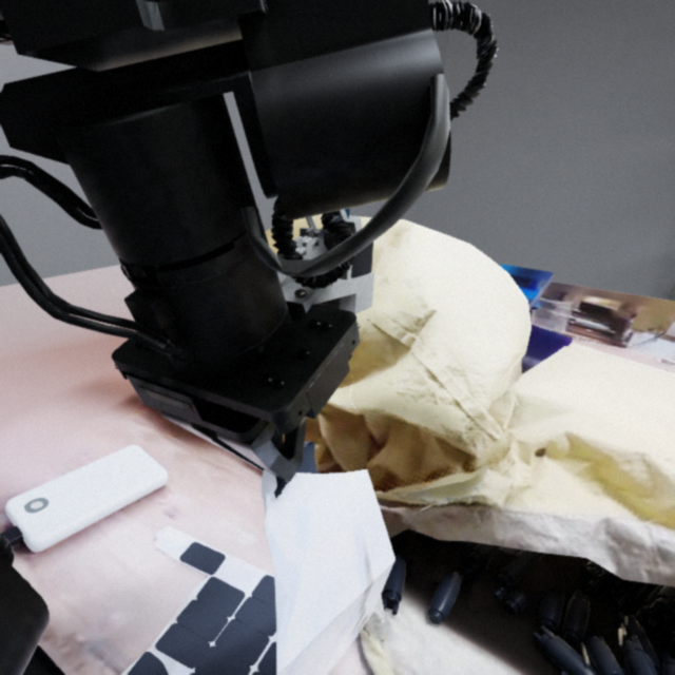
Operator: Tell me the distance from the viewpoint to the spot at column 309, row 654.
Robot: 0.324 m
Operator: If I drew a straight line from the white power bank @ column 78, row 498 to the spot at column 269, row 283, how long would it be?
Robot: 0.455 m
Operator: What's the z-distance of the white power bank @ column 78, row 498 from the camera?
Robot: 0.545 m
Operator: Give me the depth of the spot at column 402, row 289.
Robot: 0.551 m
Operator: Work out how far the spot at column 280, row 545 is from the camera's viewpoint.
Robot: 0.295 m
Operator: Camera-to-spot at column 224, row 378 range?
Robot: 0.217 m
Operator: How far apart, point to point, are the spot at column 16, row 343 and the spot at column 280, row 545?
Robot: 0.814 m
Operator: What's the camera depth reading for the spot at column 269, row 283?
Robot: 0.210 m
